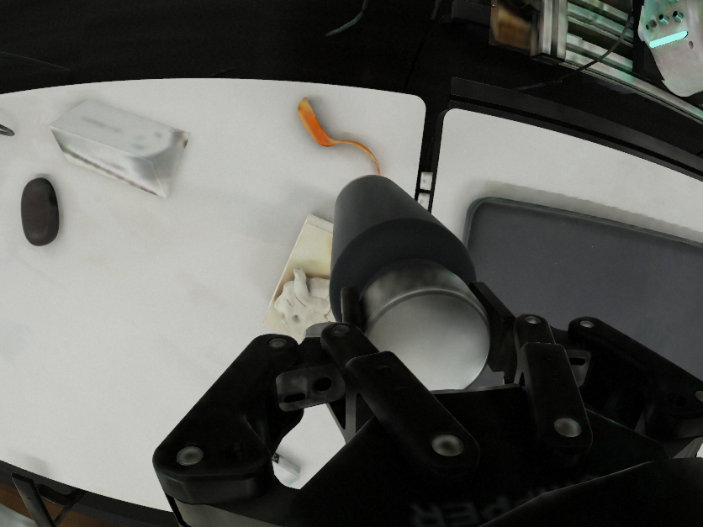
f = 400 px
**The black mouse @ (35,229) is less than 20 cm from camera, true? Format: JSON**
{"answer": false}

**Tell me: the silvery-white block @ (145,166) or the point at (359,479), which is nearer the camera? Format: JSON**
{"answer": "point at (359,479)"}

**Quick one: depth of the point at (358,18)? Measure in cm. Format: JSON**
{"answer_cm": 97}

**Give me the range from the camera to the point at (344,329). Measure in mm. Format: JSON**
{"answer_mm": 116}

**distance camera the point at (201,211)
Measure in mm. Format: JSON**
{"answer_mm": 479}

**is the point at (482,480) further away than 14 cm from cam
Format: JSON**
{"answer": false}

